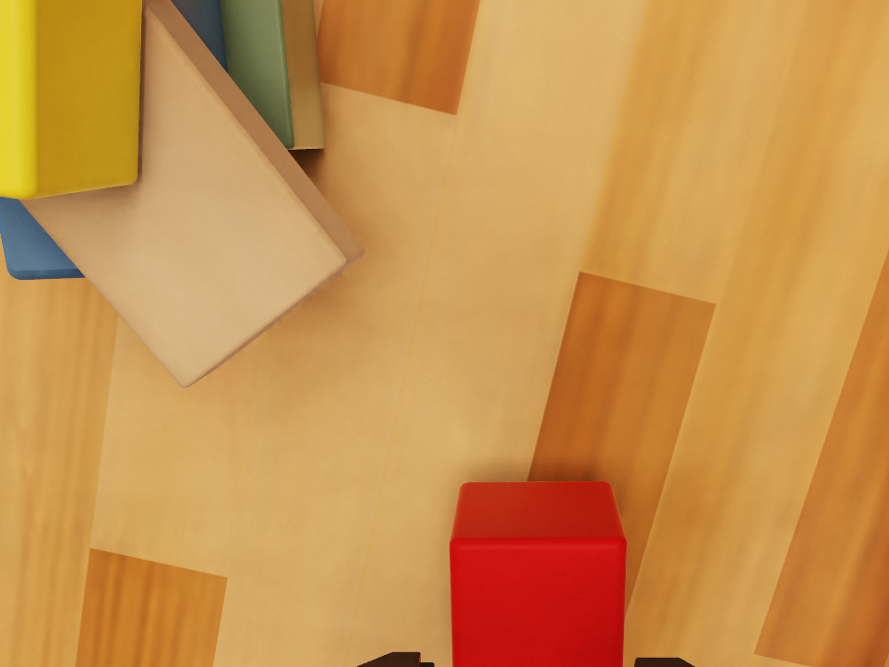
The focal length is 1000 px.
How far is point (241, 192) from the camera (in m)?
0.127
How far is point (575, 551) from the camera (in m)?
0.167
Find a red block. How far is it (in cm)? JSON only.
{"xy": [545, 542], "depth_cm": 16.7}
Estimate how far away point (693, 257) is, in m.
0.201
